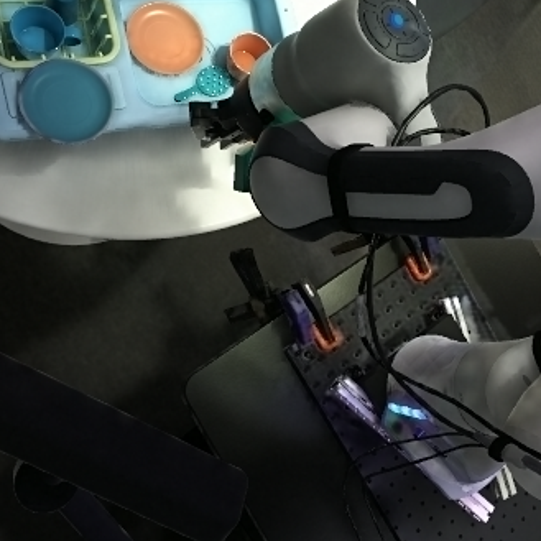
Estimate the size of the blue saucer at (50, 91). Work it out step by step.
Physical size ≈ 10.0 cm
Edge pixels: (33, 67), (100, 134)
Size in pixels = √((100 - 33)² + (134 - 67)²) = 95 px
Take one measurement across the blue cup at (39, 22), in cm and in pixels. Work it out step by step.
Physical size ≈ 6.2 cm
Edge pixels: (31, 4), (55, 53)
Size in pixels = √((55 - 31)² + (53 - 4)²) = 55 px
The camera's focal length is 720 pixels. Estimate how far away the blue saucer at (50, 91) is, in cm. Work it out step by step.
Depth = focal length × physical size / size in pixels = 720 × 10.0 / 95 = 75.8 cm
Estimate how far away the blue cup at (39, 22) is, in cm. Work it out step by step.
Depth = focal length × physical size / size in pixels = 720 × 6.2 / 55 = 81.2 cm
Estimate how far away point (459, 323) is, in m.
1.057
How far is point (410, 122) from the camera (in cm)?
58.8
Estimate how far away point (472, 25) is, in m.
2.604
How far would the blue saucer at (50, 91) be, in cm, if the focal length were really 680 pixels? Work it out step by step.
Depth = focal length × physical size / size in pixels = 680 × 10.0 / 95 = 71.6 cm
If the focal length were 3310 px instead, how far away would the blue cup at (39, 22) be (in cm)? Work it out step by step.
Depth = focal length × physical size / size in pixels = 3310 × 6.2 / 55 = 373.1 cm
